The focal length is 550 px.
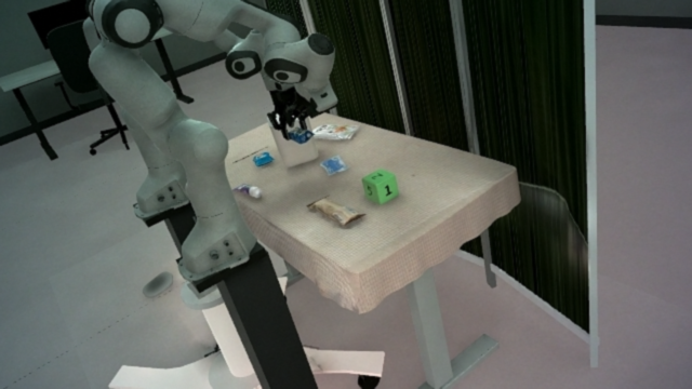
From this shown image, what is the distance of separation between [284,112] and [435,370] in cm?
95.7

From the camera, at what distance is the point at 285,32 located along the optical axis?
1.38 meters

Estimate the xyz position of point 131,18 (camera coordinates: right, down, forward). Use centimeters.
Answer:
(-42.6, -34.9, 108.2)

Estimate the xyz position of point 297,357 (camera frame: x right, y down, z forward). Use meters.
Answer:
(-0.148, 0.502, 1.680)

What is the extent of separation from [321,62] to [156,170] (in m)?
0.76

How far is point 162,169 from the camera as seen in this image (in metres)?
1.80

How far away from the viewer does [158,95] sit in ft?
4.04

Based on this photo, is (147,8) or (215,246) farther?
(215,246)

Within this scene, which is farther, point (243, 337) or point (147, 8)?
point (243, 337)

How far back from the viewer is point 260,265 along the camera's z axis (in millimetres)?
1504

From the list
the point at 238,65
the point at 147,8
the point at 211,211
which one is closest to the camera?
the point at 147,8

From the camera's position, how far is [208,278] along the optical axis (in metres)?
1.41

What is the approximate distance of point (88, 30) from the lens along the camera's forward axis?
5.218 ft

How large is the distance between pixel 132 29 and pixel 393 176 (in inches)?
31.01

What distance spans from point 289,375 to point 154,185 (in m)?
0.76

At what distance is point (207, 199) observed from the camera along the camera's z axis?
1382 millimetres

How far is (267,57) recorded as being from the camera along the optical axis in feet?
4.47
